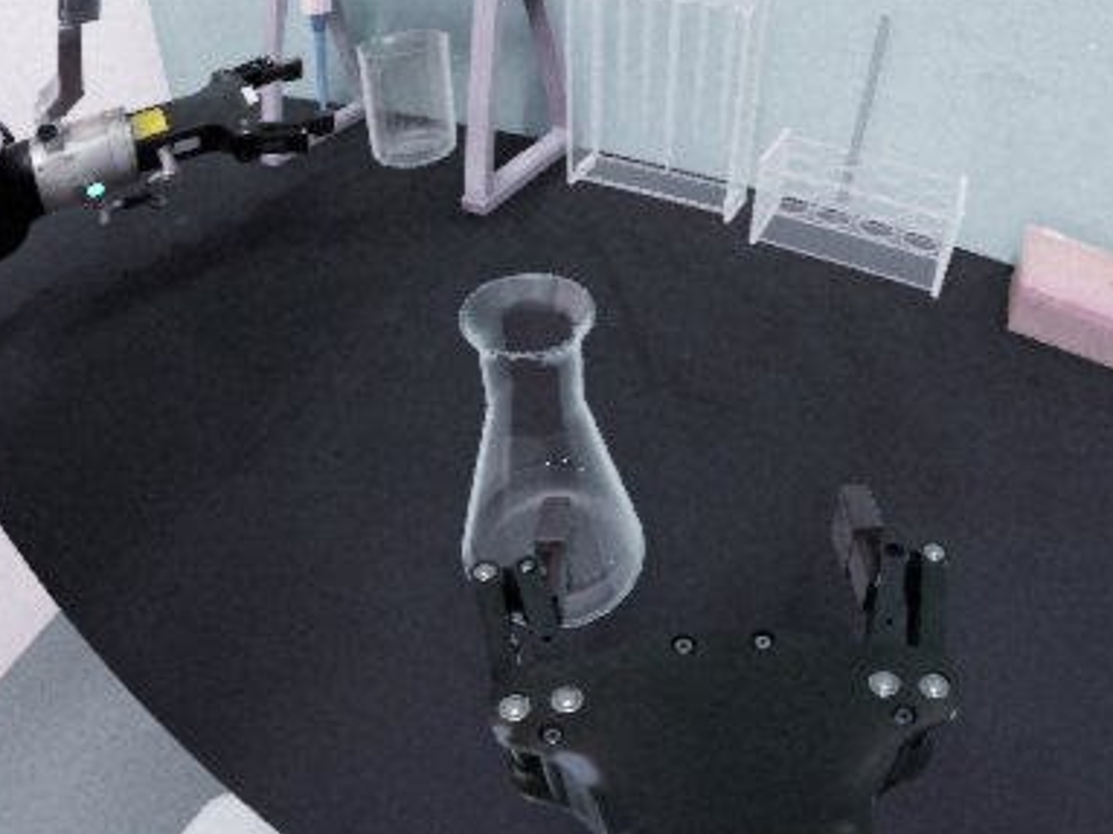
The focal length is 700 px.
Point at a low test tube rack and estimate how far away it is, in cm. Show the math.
Position in the image: (864, 248)
Edges: (755, 180), (955, 237)
Span in the image = √((955 - 755)² + (237 - 180)²) = 208 px
Actual span ≈ 15.8 cm
Depth = focal length · actual span / span in the image = 700 · 15.8 / 208 = 53.2 cm
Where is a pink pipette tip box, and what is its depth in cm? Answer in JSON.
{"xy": [1088, 289], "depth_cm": 43.5}
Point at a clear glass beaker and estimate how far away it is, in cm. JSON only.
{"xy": [419, 85], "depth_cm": 58.3}
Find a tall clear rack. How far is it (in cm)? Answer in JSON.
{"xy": [658, 184], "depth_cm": 59.6}
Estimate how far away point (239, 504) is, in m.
0.330
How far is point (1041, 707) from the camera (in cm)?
26.4
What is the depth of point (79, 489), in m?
0.319
